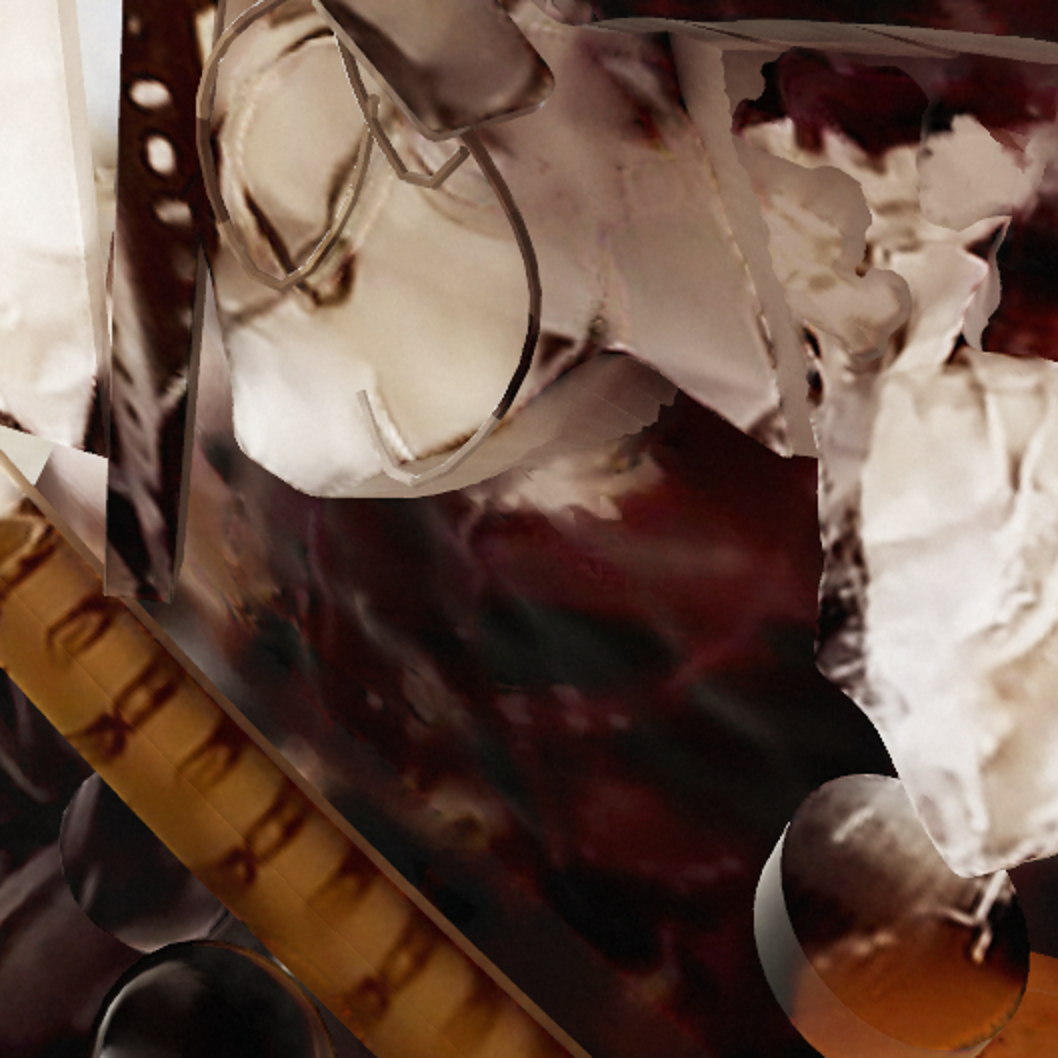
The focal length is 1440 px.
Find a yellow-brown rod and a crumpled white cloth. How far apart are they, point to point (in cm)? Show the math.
Yellow-brown rod: at (401, 943), depth ≈ 64.0 cm
Crumpled white cloth: at (1027, 579), depth ≈ 51.3 cm
Gap in the image plane ≈ 28.7 cm
Depth gap = 64.0 − 51.3 = 12.7 cm
Straight-line distance = √(gap in the image plane² + depth gap²) = √(28.7² + 12.7²) = 31.4 cm
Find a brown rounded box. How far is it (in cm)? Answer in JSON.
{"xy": [427, 33], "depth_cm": 41.4}
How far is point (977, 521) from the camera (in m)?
0.522
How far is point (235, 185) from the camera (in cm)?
49.4
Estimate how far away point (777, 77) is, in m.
0.557
